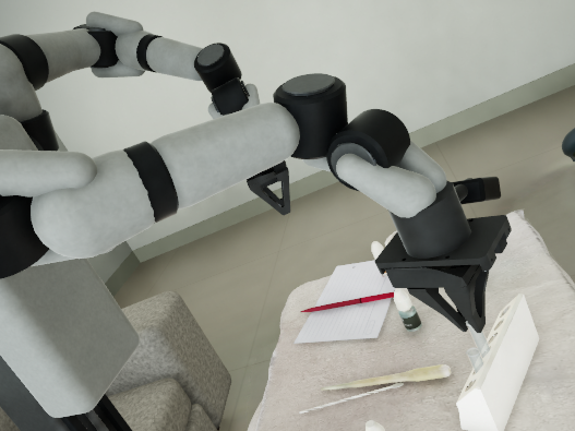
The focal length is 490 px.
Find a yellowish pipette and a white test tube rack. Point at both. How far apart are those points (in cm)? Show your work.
Yellowish pipette: pixel (431, 370), depth ≈ 54.1 cm
White test tube rack: pixel (499, 399), depth ≈ 45.1 cm
Difference in the image plane ≈ 2.7 cm
Depth difference = 54.1 − 45.1 = 9.0 cm
Total distance = √(difference in the image plane² + depth difference²) = √(2.7² + 9.0²) = 9.4 cm
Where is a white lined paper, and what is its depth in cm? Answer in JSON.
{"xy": [371, 321], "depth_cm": 69.0}
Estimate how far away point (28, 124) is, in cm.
73.6
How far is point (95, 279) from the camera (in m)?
0.760
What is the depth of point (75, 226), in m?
0.347
